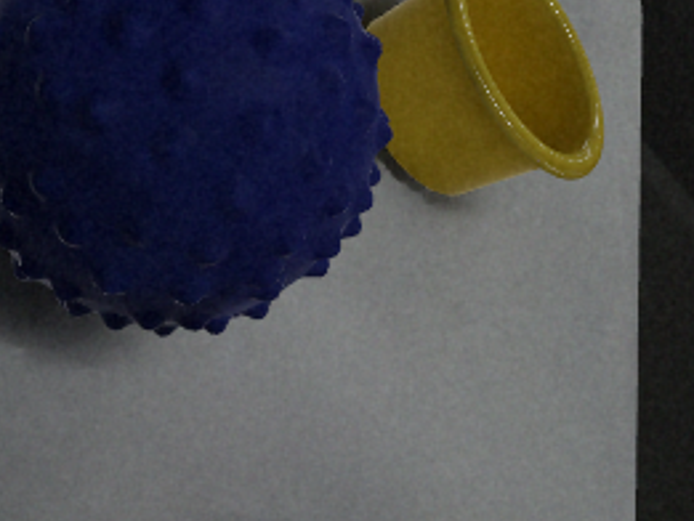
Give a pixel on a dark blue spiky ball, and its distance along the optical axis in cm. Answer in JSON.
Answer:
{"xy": [160, 91], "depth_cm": 13.0}

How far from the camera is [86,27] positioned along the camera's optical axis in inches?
5.15

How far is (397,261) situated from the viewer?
29.3 centimetres

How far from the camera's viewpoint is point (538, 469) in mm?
319

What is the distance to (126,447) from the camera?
19.3 centimetres

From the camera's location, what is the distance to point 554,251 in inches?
14.86

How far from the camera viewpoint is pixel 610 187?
17.31 inches

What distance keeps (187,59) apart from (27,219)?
0.039 metres

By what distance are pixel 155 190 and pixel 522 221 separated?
24.9cm

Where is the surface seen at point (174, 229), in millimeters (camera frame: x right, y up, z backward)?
(-28, 5, -138)

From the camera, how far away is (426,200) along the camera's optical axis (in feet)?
1.040

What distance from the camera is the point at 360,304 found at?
272 millimetres

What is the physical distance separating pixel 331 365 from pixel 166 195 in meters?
0.127

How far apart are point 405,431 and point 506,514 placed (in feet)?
0.163

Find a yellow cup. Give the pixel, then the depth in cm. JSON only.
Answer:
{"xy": [503, 81], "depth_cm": 34.8}

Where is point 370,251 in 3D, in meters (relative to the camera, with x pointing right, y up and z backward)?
(0.006, 0.004, -0.284)
